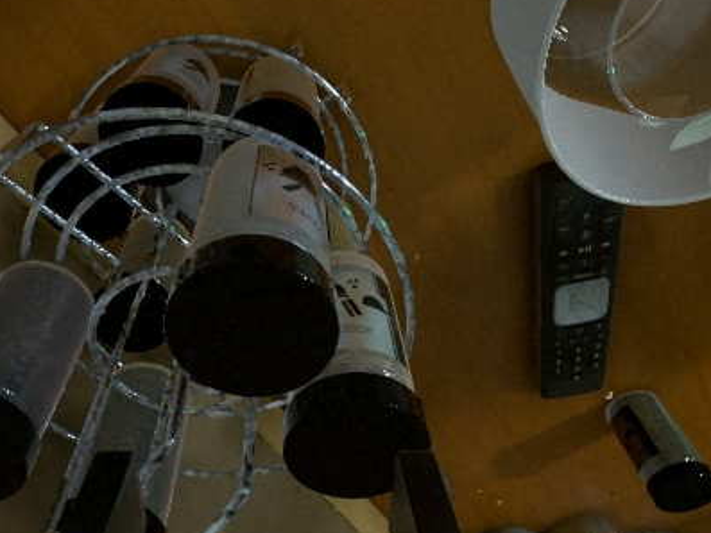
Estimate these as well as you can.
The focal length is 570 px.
(1) How much more forward travel do the fingers need to be level with the spice jar seen at (x=29, y=331)? (Unit: cm) Tell me briefly.
Solution: 8.8 centimeters more.
(2) For alignment with the black remote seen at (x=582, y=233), is a rightward move of the end effector required?
Solution: yes
(3) Figure out whether the spot at pixel (x=597, y=274) lies left or right of the hand. Tell me briefly.
Solution: Confirmed: right.
(4) Is the gripper currently to the right of the spice jar seen at (x=29, y=331), so that it must move left?
Solution: yes
(5) What's the distance between the gripper's fingertips and the metal spice rack seen at (x=179, y=195)? (Unit: cm) Tell me briefly.
Solution: 27.6 centimeters.
